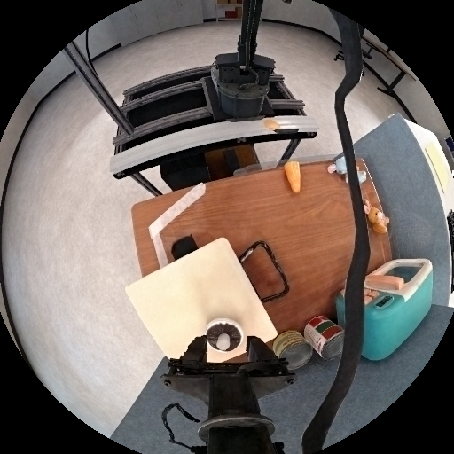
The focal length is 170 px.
**Which is the closer one to the gripper tips, the toy bunny near x=376, y=215 or the carrot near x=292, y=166?**
the carrot

**How much lateral travel brings the tool tip in line with pixel x=229, y=292? I need it in centimetres.**
0.2 cm right

**What's the horizontal offset of pixel x=208, y=150 from the tool tip in this view? I need it in centimetres.**
4.0 cm left

**Give the along-axis distance from the fingertip plane to pixel x=208, y=150. I need it in centimetres.**
approximately 15.2 cm

**How far do I shift left or right to line up with pixel x=289, y=304? I need it in centimetres.**
11.8 cm right

**How far forward must the end effector still travel before its fingertips draw level with pixel x=229, y=292? I need it in centimetres.**
approximately 3.4 cm

**How far ahead of your fingertips is pixel x=289, y=304, counting only the way the gripper faces? I need it in centimetres.**
approximately 13.6 cm

